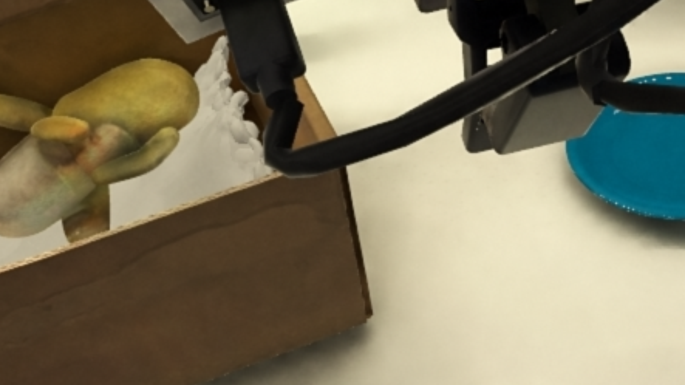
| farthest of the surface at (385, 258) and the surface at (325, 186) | the surface at (385, 258) |
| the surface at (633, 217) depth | 0.583 m |
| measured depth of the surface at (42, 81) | 0.598 m |
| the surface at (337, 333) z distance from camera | 0.549 m |
